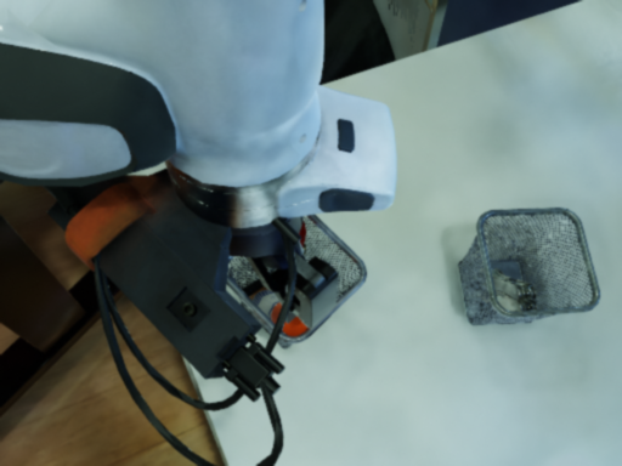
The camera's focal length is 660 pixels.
The grey mesh organiser at (321, 226) and the spot at pixel (544, 199): which of them is farther from the lens? the spot at pixel (544, 199)
Depth ordering question: the spot at pixel (188, 381) in front of the spot at pixel (129, 13) relative to the camera? (Y/N) N
distance camera the spot at pixel (509, 143)
In cm, please. Roughly is fine. 75 cm
What is the true 3D distance from the spot at pixel (478, 44) to the spot at pixel (544, 199) (cm)? Roughly is fine. 21 cm
